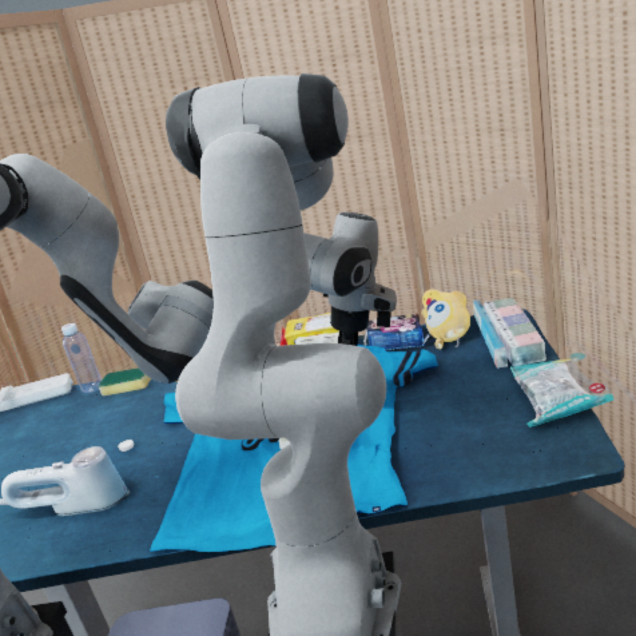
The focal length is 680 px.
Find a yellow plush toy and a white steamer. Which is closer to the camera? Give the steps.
Yellow plush toy: pixel (456, 321), depth ≈ 159.3 cm
White steamer: pixel (88, 487), depth ≈ 120.9 cm
Depths: 120.9 < 159.3
Closer to the camera: white steamer
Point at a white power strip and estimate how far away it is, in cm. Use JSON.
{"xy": [62, 382], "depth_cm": 168.8}
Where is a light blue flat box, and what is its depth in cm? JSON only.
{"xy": [500, 358], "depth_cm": 148.0}
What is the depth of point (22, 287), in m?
2.041
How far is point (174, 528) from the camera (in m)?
1.147
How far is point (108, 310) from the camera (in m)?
1.046
